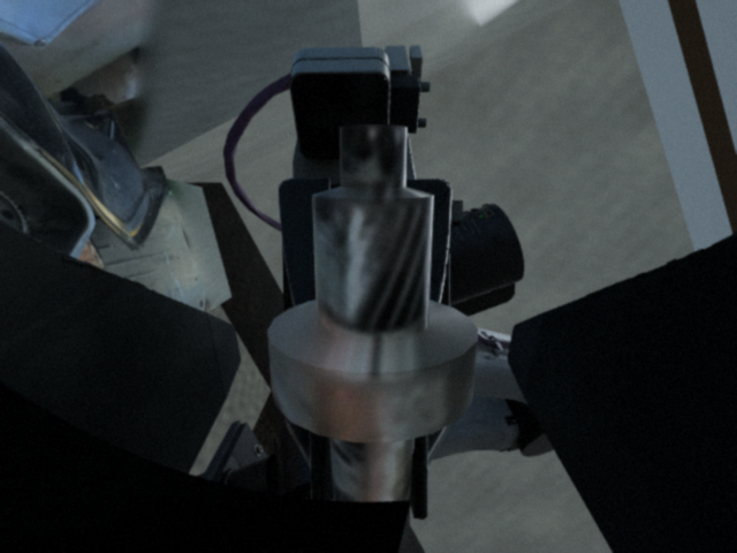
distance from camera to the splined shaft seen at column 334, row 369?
The splined shaft seen at column 334, row 369 sits about 7 centimeters away.
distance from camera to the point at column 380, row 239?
The point at column 380, row 239 sits about 8 centimeters away.
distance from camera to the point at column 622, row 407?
The point at column 622, row 407 sits about 6 centimeters away.
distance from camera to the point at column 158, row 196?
The point at column 158, row 196 sits about 79 centimeters away.
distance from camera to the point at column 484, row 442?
The point at column 484, row 442 sits about 45 centimeters away.
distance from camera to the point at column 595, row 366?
The point at column 595, row 366 sits about 7 centimeters away.
